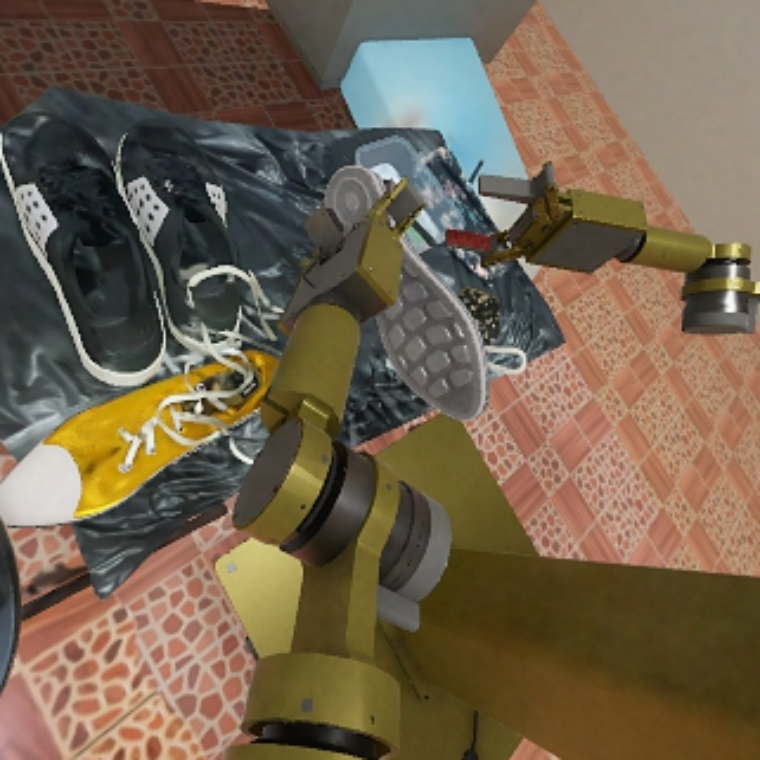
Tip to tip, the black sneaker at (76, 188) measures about 32.7 cm.
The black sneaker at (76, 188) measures 11.5 cm across.
